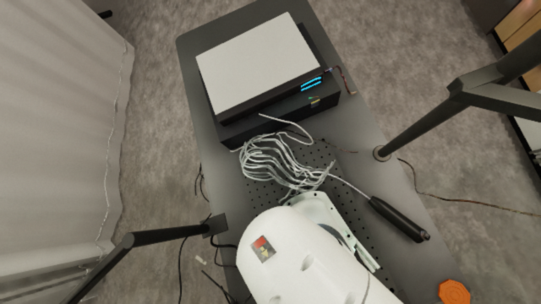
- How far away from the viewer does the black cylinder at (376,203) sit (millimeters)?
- 542 mm
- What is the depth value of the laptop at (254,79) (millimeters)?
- 605 mm
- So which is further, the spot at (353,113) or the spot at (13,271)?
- the spot at (13,271)
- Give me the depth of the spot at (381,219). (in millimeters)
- 561 mm
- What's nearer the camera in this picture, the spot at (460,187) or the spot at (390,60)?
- the spot at (460,187)
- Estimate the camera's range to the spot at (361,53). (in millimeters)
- 1676 mm
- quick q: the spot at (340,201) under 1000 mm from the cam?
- yes
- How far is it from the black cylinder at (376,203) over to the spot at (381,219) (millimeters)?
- 61 mm
